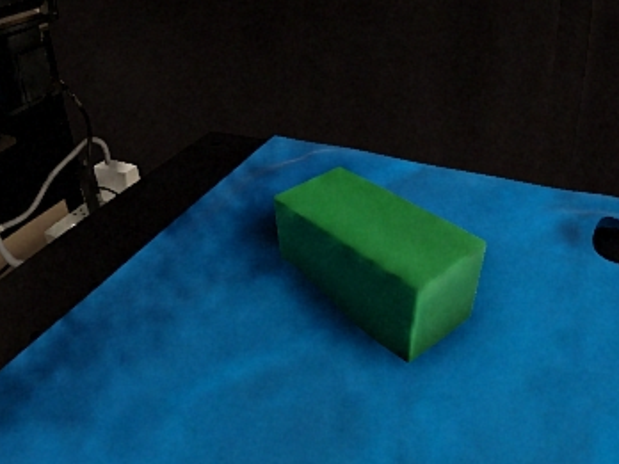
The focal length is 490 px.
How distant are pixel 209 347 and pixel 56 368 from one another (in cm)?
4.6

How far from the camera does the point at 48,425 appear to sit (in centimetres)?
11.0

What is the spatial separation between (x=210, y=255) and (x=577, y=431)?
0.127m

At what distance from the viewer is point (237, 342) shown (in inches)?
5.44

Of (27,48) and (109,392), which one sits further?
(27,48)

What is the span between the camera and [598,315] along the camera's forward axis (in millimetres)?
135

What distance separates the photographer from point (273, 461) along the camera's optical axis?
0.109 metres

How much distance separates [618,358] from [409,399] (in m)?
0.063

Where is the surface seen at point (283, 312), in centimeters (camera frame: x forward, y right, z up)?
(14.6, -0.7, -2.4)

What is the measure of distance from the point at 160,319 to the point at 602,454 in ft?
0.420

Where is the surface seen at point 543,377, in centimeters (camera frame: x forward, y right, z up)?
(12.1, 6.4, -4.1)

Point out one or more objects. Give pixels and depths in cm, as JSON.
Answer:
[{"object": "green block", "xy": [417, 258], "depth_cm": 12.3}]

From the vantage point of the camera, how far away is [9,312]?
0.154 m

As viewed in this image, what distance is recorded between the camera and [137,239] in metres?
0.189

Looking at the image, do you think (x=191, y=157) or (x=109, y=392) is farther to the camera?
(x=191, y=157)

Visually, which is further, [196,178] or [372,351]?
[196,178]

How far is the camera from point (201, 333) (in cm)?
14.0

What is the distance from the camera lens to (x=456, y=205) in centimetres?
19.1
